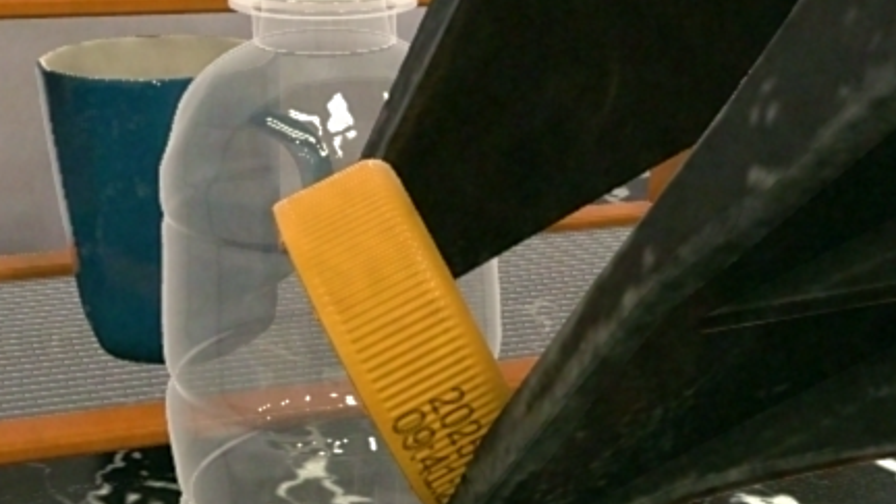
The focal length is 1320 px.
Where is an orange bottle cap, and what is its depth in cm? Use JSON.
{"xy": [409, 339], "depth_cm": 12.5}
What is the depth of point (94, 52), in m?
0.503
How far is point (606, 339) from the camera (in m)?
0.116
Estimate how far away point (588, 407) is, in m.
0.121
